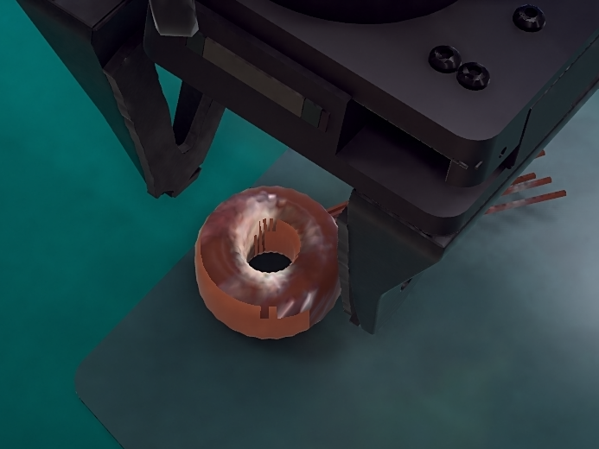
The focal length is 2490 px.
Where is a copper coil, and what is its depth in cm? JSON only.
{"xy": [289, 293], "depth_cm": 53.2}
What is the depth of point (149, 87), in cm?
49.8
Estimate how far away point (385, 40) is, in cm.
44.2
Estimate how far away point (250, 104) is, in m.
0.46
